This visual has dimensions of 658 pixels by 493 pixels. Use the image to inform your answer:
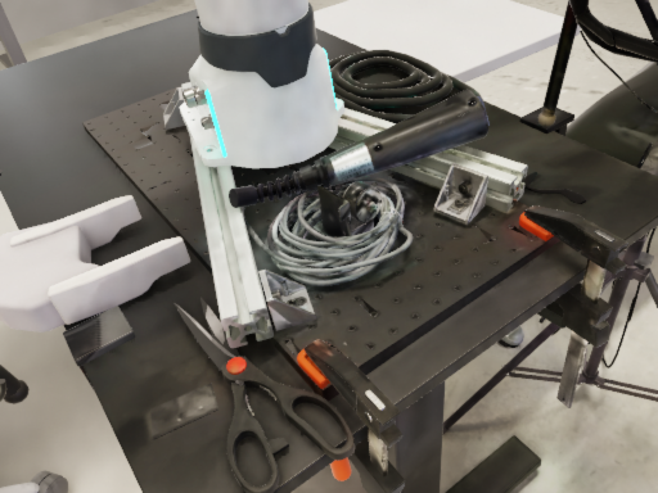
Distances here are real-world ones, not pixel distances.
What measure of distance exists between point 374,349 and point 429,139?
0.749 feet

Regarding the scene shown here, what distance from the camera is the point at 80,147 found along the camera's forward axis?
80.3 cm

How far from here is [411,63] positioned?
85.3 cm

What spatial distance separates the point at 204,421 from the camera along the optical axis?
448mm

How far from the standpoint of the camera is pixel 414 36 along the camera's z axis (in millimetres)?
1121

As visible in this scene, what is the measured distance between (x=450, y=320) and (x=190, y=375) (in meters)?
0.230

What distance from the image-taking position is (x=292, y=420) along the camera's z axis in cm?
43.2

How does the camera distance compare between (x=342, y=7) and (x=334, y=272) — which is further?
(x=342, y=7)

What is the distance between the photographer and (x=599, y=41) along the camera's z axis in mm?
320

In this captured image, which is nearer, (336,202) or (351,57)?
(336,202)

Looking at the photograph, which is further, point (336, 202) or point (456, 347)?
point (336, 202)

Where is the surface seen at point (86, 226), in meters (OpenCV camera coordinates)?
(-0.257, -0.021, 0.603)

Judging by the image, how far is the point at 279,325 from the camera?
48.8 cm

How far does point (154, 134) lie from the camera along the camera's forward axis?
2.579 ft

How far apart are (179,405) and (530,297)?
31.8 cm

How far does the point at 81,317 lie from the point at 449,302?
1.128 feet

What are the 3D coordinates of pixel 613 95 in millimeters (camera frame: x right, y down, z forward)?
(898, -476, 1791)
